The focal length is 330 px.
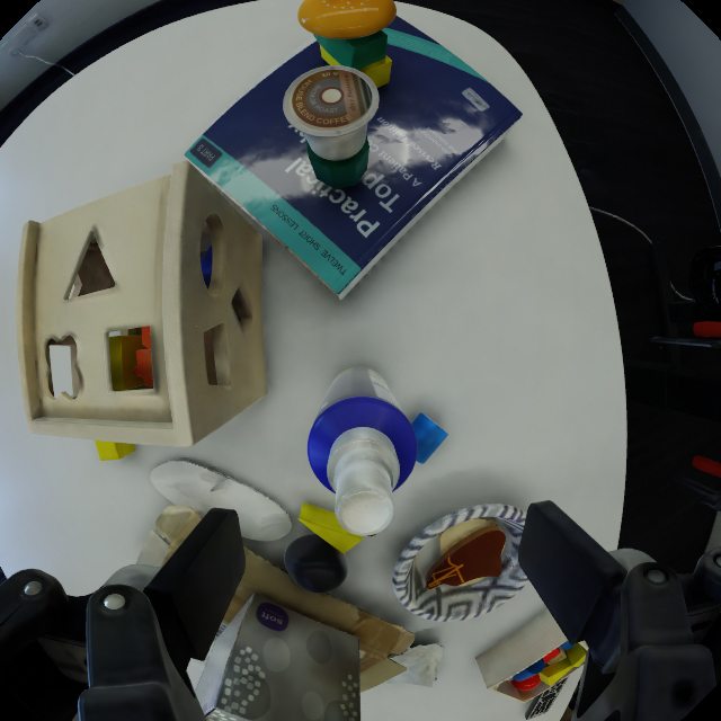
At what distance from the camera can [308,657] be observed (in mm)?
198

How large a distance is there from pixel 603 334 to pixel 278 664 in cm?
42.4

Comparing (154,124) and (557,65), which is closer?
(154,124)

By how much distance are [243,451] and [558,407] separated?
0.302 m

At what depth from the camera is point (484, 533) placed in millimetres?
271

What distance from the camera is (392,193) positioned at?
222mm

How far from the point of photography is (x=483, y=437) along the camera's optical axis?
285mm

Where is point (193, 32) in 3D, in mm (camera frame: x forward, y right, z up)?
(239, -218, 428)

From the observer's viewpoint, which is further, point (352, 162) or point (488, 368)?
point (488, 368)

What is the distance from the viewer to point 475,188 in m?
0.267

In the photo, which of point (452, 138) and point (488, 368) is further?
point (488, 368)

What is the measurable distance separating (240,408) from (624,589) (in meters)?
0.211

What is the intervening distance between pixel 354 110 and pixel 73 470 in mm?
455

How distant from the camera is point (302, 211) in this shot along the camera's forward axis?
0.727 feet

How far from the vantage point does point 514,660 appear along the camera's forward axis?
0.269 meters

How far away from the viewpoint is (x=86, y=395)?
0.473 feet

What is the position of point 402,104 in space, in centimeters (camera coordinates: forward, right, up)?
(21.1, 3.4, 20.7)

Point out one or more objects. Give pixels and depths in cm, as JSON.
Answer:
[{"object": "wooden shape sorter cube", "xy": [92, 250], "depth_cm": 19.4}, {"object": "brown toy", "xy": [487, 551], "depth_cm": 27.2}, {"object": "small cup", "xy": [325, 116], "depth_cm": 13.0}, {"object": "spray bottle", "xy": [357, 406], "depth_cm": 14.0}]
